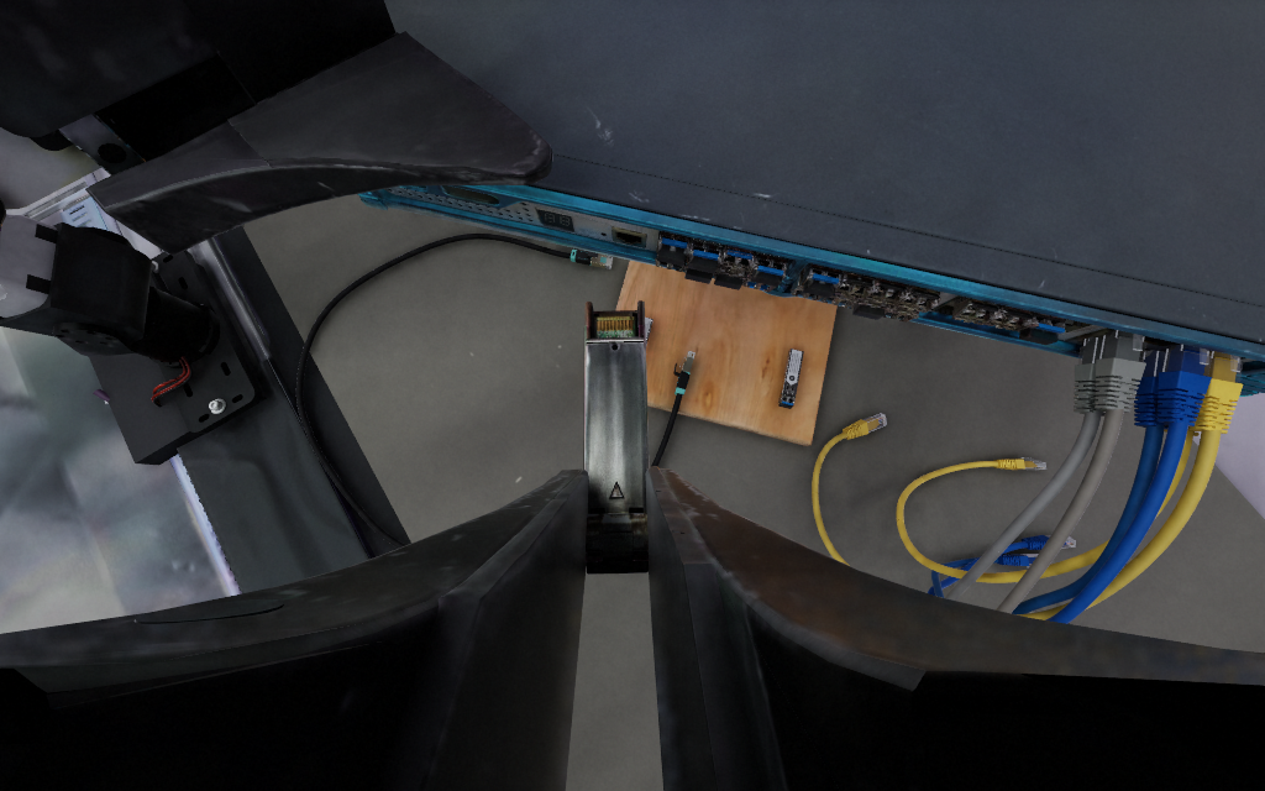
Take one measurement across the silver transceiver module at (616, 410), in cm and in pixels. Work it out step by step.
True size ≈ 5.7 cm
Opposite edges: (616, 310), (616, 573)
Size in the image = 573 - 310 = 263 px
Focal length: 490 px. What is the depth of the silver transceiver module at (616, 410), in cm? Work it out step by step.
Depth = focal length * true size / size in the image = 490 * 5.7 / 263 = 10.6 cm
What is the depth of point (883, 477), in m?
0.481
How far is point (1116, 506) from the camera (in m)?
0.472
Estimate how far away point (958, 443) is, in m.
0.487
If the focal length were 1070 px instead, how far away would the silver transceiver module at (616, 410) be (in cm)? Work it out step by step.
Depth = focal length * true size / size in the image = 1070 * 5.7 / 263 = 23.2 cm
